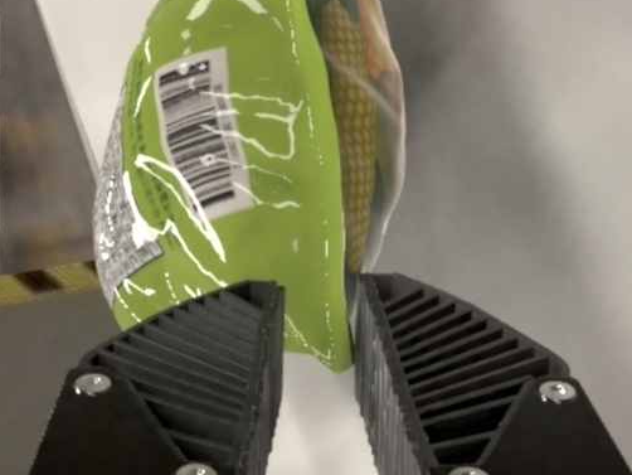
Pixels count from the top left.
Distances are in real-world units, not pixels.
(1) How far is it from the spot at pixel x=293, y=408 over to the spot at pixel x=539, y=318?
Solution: Approximately 7.5 in.
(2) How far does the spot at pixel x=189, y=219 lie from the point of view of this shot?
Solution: Approximately 8.3 in.
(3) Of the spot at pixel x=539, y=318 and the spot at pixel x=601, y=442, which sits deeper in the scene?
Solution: The spot at pixel x=539, y=318.
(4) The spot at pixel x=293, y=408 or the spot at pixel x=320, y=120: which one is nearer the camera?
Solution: The spot at pixel x=320, y=120.
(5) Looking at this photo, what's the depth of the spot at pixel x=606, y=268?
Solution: Approximately 8.7 in.
